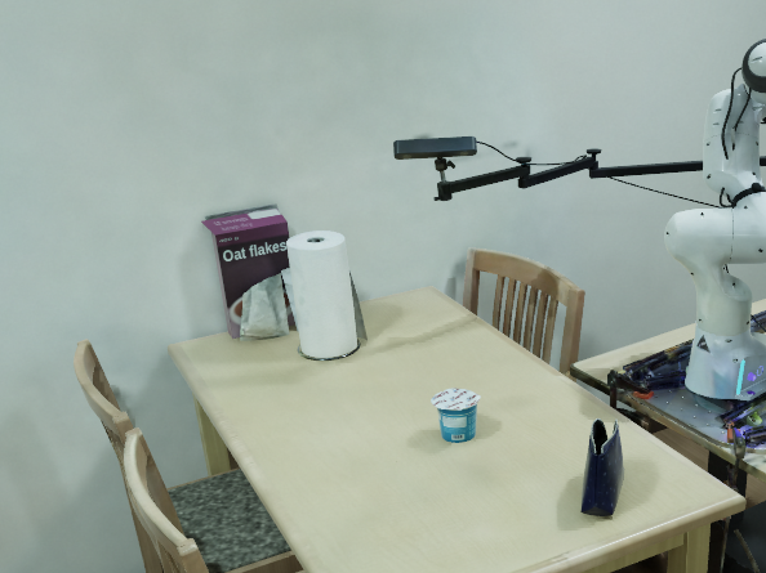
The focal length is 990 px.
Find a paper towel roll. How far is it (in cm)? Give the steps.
Location: (317, 314)
Edges: (318, 230), (336, 356)
Size in pixels = sqrt((336 - 318)^2 + (356 - 230)^2) = 127 px
Real size ≈ 30.5 cm
Depth = focal length * real size / size in pixels = 990 * 30.5 / 127 = 237.8 cm
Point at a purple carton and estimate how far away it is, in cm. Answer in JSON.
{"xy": [262, 251], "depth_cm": 250.6}
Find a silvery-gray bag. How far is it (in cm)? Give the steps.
Location: (258, 314)
Edges: (257, 283), (265, 339)
Size in pixels = sqrt((265 - 257)^2 + (339 - 283)^2) = 57 px
Real size ≈ 14.5 cm
Depth = focal length * real size / size in pixels = 990 * 14.5 / 57 = 251.8 cm
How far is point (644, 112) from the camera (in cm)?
302.9
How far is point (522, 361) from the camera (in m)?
2.361
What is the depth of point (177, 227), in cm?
245.4
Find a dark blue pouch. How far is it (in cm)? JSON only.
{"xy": [599, 465], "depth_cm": 171.9}
